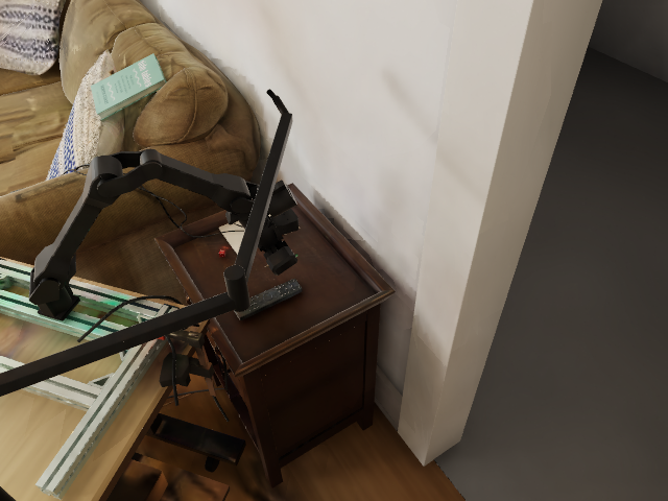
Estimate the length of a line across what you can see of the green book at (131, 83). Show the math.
Actual size ≈ 23.8 cm
Endpoints: (95, 103), (161, 68)
Size in pixels = √((161 − 95)² + (103 − 68)²) = 75 px
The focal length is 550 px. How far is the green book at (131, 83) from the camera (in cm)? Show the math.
Distance from the camera = focal length × actual size / size in pixels = 550 × 23.8 / 75 = 174.5 cm
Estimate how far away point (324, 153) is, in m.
1.477
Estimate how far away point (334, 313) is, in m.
1.309
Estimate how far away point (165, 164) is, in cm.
102.2
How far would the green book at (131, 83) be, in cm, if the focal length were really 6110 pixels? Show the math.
Distance from the camera = focal length × actual size / size in pixels = 6110 × 23.8 / 75 = 1938.9 cm
